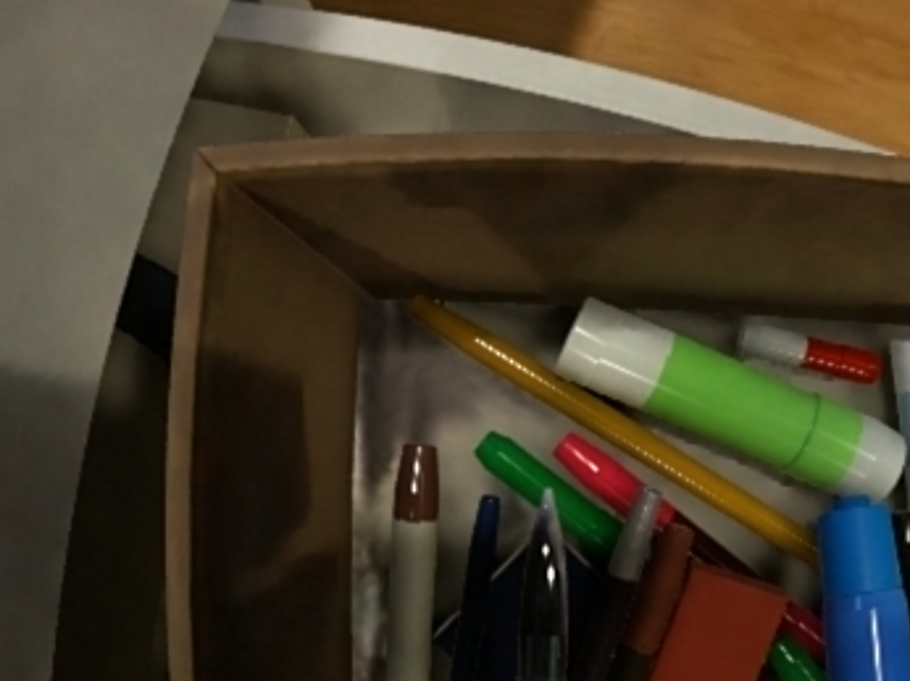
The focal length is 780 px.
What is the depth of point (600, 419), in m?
0.167
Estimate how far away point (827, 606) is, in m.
0.153
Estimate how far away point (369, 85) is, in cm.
20.8
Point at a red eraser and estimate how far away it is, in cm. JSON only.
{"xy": [716, 661], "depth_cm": 15.4}
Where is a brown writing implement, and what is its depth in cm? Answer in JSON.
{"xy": [650, 616], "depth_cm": 15.5}
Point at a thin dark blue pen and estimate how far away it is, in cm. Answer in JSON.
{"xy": [477, 579], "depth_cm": 15.6}
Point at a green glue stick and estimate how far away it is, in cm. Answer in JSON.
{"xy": [627, 343], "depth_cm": 15.7}
